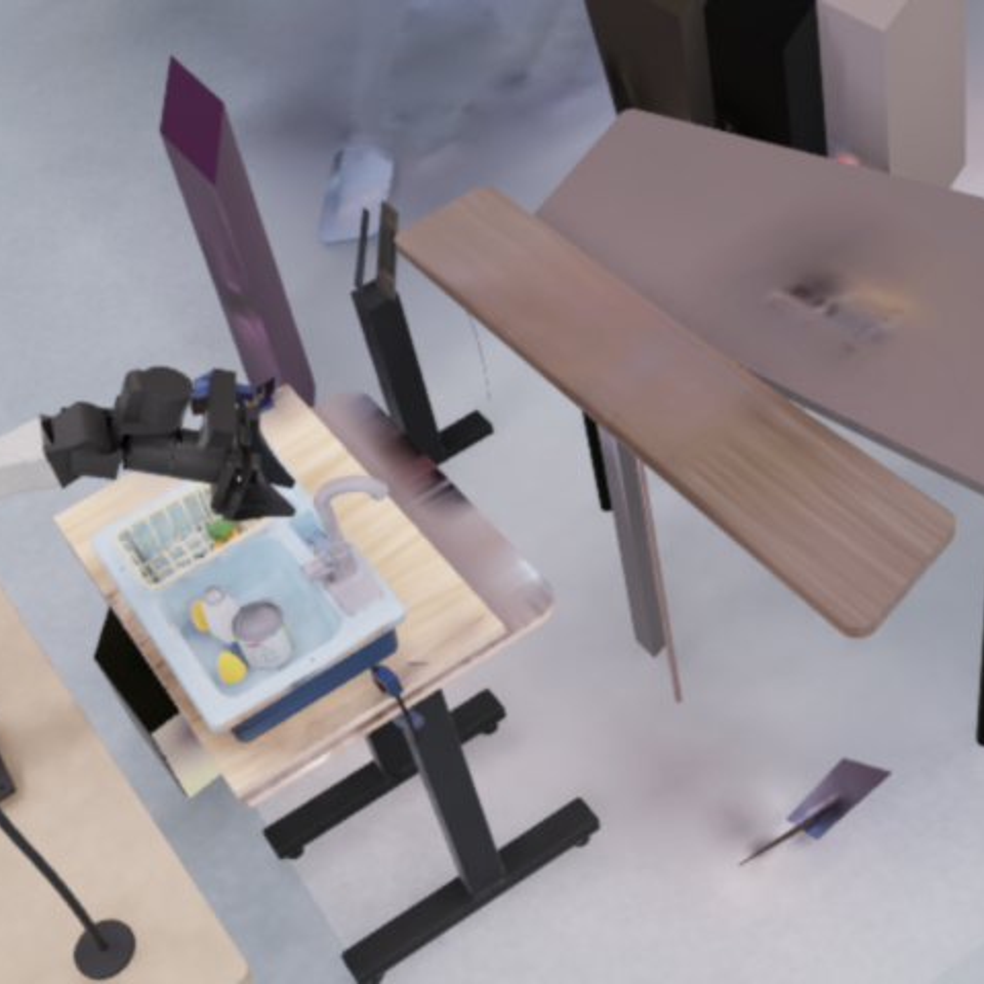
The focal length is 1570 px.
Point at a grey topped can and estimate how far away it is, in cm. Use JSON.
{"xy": [261, 654], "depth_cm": 189.2}
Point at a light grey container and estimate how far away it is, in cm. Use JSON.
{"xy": [220, 626], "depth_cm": 193.5}
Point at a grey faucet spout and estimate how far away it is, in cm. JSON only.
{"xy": [335, 531], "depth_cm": 184.6}
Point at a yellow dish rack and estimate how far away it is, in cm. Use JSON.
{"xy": [195, 564], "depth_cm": 197.5}
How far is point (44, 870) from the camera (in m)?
1.649
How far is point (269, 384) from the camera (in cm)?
230.8
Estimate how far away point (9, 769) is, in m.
2.002
